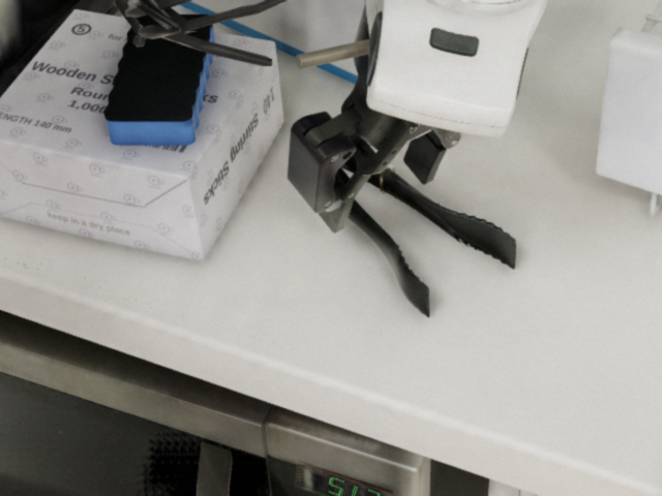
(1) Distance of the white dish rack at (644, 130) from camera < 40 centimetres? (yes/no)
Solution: No.
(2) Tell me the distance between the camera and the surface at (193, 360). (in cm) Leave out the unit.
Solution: 75.3
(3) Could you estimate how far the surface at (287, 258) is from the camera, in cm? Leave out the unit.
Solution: 78.2
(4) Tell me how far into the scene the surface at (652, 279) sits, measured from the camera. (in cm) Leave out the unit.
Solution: 75.7
